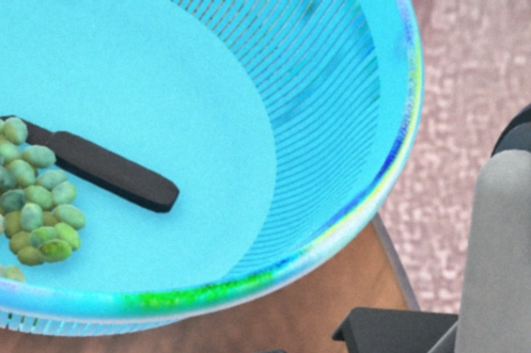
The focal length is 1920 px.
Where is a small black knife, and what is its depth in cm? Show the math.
Position in the image: (77, 149)
Edges: (86, 181), (103, 147)
Apparent size = √((103 − 86)² + (181 − 147)²) = 38 px
Actual size ≈ 1.7 cm
Distance = focal length × actual size ÷ apparent size = 1920 × 1.7 ÷ 38 = 85.9 cm
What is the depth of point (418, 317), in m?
0.672
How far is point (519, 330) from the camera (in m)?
0.582
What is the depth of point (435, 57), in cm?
195.3
